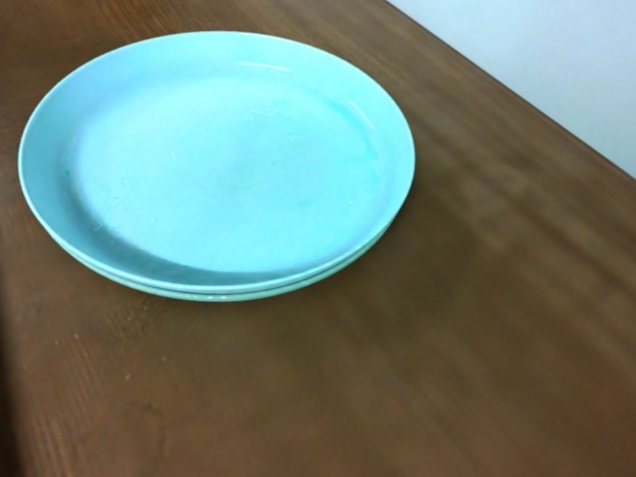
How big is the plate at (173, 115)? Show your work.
Real size: about 18.2 cm
Edge pixels: (18, 162), (414, 162)
Size in the image = 414 - 18 = 396 px
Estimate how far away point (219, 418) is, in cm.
14.0
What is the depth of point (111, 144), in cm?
19.6
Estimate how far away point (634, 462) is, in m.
0.155
